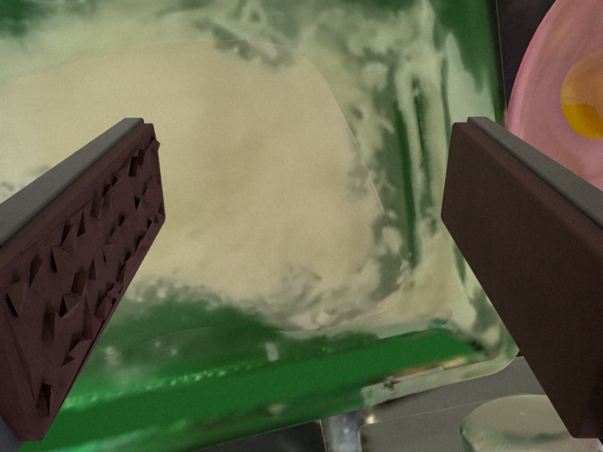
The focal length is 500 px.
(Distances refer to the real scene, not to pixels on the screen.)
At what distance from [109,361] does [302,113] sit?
14.5cm

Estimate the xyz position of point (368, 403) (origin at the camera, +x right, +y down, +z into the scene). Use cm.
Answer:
(2.9, 7.6, 21.6)

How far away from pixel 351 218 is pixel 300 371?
0.076 meters

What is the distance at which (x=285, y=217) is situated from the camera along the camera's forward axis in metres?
0.236

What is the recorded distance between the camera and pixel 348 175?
0.245 meters

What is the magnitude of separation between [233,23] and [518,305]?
20.9cm

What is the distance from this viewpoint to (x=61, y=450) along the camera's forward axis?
0.195 metres

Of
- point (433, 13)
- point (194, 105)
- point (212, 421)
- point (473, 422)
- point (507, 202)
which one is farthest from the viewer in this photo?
point (433, 13)

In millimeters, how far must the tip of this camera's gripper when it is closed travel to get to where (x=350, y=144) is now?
155

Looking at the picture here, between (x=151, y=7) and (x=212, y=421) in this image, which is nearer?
(x=212, y=421)

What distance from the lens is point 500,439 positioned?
0.158 meters

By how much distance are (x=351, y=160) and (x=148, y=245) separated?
0.565ft

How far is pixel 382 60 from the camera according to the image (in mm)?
251

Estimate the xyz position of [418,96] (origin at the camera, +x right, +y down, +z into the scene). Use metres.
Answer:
(0.060, -0.066, 0.256)

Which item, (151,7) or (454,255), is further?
(454,255)

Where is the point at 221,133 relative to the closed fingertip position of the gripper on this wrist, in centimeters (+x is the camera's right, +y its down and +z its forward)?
(-3.7, -3.2, 13.2)

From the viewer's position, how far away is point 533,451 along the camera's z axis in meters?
0.152

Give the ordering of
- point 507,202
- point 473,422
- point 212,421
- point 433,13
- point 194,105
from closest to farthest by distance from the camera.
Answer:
point 507,202 → point 473,422 → point 212,421 → point 194,105 → point 433,13

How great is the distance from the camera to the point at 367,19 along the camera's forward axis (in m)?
0.248

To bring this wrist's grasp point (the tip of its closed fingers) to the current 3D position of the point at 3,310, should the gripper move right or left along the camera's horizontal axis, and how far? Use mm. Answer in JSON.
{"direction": "left", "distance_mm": 27}

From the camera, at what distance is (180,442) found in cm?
19.7

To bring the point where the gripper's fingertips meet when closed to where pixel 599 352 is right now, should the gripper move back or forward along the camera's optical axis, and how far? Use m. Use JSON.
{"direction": "back", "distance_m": 0.049}

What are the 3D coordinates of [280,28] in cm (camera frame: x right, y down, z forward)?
(-1.0, -9.4, 23.9)

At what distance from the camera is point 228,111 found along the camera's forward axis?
0.749 ft

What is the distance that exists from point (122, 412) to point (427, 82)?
0.689 feet

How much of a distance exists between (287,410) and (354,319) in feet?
0.204

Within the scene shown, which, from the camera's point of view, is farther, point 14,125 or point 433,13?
point 433,13
